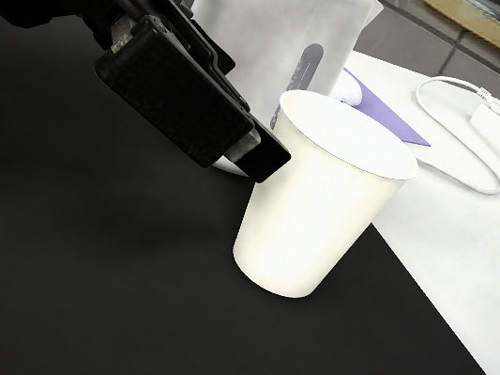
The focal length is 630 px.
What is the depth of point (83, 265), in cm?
33.1
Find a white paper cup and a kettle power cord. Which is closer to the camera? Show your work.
White paper cup: at (325, 167), depth ≈ 33.4 cm
Kettle power cord: at (461, 179), depth ≈ 75.1 cm
Compare the depths: 33.4 < 75.1
Closer: white paper cup
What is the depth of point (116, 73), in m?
0.217
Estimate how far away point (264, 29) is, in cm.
43.2
